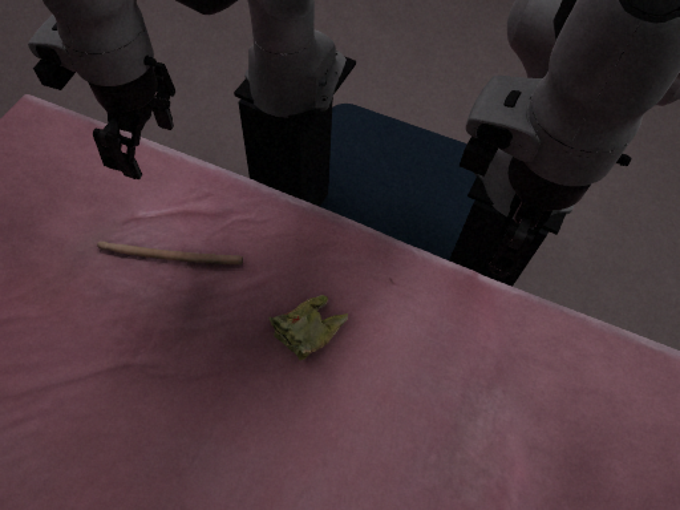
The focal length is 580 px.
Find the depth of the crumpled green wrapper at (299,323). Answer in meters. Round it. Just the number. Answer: 0.88
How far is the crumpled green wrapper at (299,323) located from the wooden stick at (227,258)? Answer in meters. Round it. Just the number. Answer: 0.17
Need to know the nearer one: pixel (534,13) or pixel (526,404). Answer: pixel (534,13)
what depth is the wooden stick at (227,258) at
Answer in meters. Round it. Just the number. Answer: 0.95
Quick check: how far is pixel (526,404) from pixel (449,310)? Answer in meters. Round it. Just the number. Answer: 0.18
